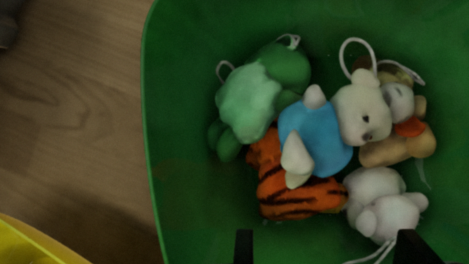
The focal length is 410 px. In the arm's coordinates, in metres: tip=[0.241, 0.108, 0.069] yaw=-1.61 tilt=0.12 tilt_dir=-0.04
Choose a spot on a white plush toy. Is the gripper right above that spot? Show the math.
White plush toy: pixel (382, 219)
Where the gripper would land: (304, 213)
Gap right in the image ≈ 0.046 m
Gap up in the image ≈ -0.002 m
Image right, in the arm's axes = (cos(yaw), sin(yaw)) = (cos(-1.61), sin(-1.61)) = (-0.039, -0.999)
Image up, in the arm's axes = (-sin(yaw), cos(yaw)) = (0.999, -0.039)
Move = gap right * image right + gap up * image up = 0.046 * (-0.039, -0.999) + (-0.002) * (0.999, -0.039) = (-0.004, -0.046) m
Goal = tip + move = (0.241, 0.108) + (-0.004, -0.046) = (0.237, 0.062) m
Length of the move = sqrt((-0.004)^2 + (-0.046)^2) = 0.046 m
Lined up (within 0.02 m)? 0.046 >= 0.02, so no
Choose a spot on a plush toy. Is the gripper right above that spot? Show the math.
Plush toy: pixel (361, 106)
Where the gripper would land: (304, 213)
Gap right in the image ≈ 0.027 m
Gap up in the image ≈ 0.061 m
Image right, in the arm's axes = (cos(yaw), sin(yaw)) = (cos(-1.61), sin(-1.61)) = (-0.039, -0.999)
Image up, in the arm's axes = (-sin(yaw), cos(yaw)) = (0.999, -0.039)
Move = gap right * image right + gap up * image up = 0.027 * (-0.039, -0.999) + 0.061 * (0.999, -0.039) = (0.060, -0.029) m
Goal = tip + move = (0.241, 0.108) + (0.060, -0.029) = (0.301, 0.079) m
Length of the move = sqrt(0.060^2 + (-0.029)^2) = 0.067 m
Lined up (within 0.02 m)? 0.067 >= 0.02, so no
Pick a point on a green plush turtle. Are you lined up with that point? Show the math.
Green plush turtle: pixel (241, 121)
Where the gripper would land: (304, 213)
Gap right in the image ≈ -0.036 m
Gap up in the image ≈ 0.051 m
Image right, in the arm's axes = (cos(yaw), sin(yaw)) = (cos(-1.61), sin(-1.61)) = (-0.039, -0.999)
Image up, in the arm's axes = (-sin(yaw), cos(yaw)) = (0.999, -0.039)
Move = gap right * image right + gap up * image up = -0.036 * (-0.039, -0.999) + 0.051 * (0.999, -0.039) = (0.052, 0.034) m
Goal = tip + move = (0.241, 0.108) + (0.052, 0.034) = (0.293, 0.142) m
Length of the move = sqrt(0.052^2 + 0.034^2) = 0.062 m
Lined up (within 0.02 m)? 0.062 >= 0.02, so no
